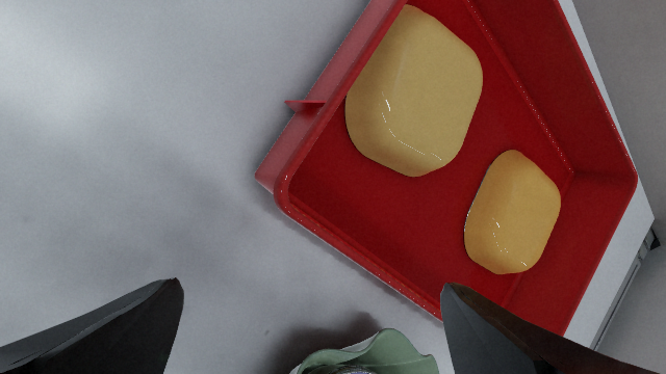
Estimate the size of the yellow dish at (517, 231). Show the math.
Actual span ~ 13.5 cm
Edges: (488, 270), (535, 164)
Span in pixels = sqrt((535 - 488)**2 + (270 - 164)**2) = 116 px
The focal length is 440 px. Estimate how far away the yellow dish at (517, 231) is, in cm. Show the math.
Depth = focal length * actual span / span in pixels = 440 * 13.5 / 116 = 51.2 cm
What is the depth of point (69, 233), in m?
0.28
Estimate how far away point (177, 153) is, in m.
0.30
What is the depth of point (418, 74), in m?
0.36
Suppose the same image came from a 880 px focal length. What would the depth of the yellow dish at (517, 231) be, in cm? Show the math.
Depth = focal length * actual span / span in pixels = 880 * 13.5 / 116 = 102.4 cm
